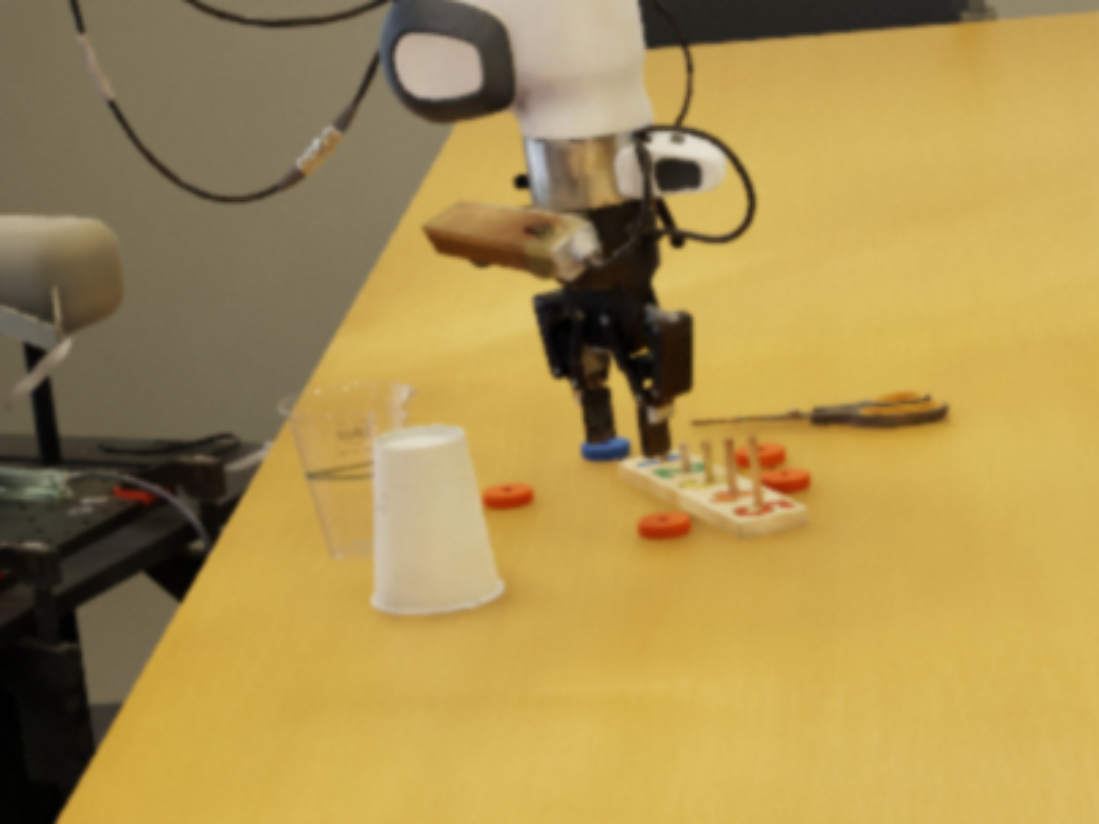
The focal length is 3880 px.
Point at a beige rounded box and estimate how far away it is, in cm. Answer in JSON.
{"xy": [66, 296], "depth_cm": 308.2}
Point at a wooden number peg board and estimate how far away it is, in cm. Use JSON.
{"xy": [694, 478], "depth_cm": 275.9}
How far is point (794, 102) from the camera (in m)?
4.337
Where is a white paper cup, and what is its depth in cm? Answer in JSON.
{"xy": [421, 566], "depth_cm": 252.7}
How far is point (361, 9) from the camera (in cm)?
265.4
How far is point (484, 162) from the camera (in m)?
4.132
